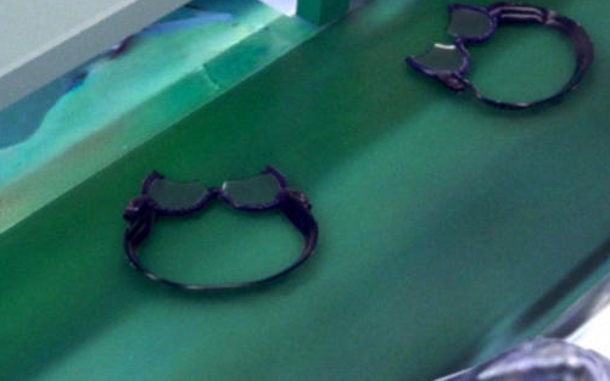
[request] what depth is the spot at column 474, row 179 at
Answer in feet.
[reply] That's 5.1 ft.
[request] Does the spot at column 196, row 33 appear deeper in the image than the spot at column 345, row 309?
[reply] yes
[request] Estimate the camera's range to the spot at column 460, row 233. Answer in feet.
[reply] Maybe 4.9 ft.
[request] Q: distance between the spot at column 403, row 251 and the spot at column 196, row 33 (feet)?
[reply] I'd say 1.2 ft.
